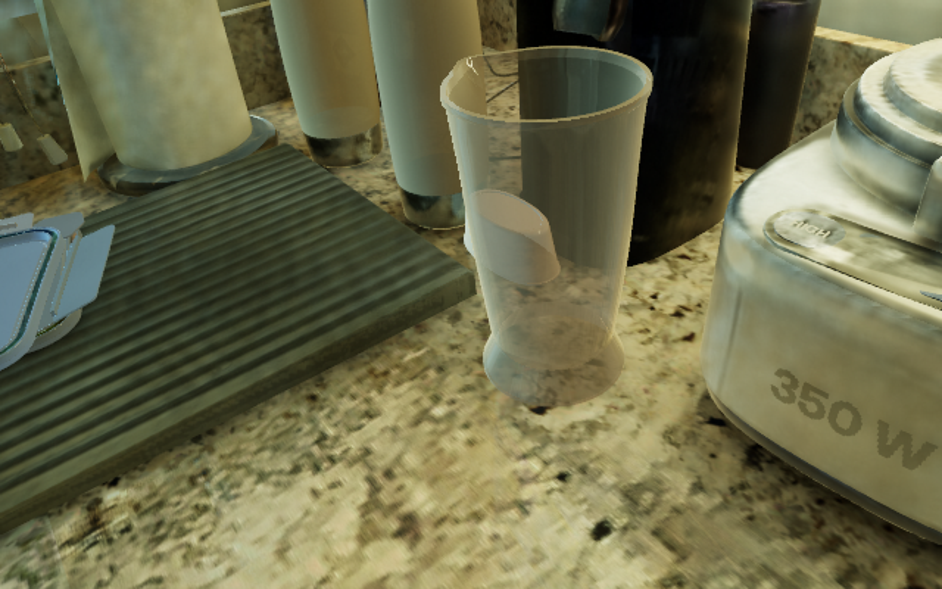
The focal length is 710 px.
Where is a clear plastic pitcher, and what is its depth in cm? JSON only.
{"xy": [557, 256], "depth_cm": 35.7}
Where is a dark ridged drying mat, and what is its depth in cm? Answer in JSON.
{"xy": [314, 273], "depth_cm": 52.5}
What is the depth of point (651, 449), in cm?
39.0
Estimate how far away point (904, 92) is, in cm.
33.8
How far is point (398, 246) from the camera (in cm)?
54.1
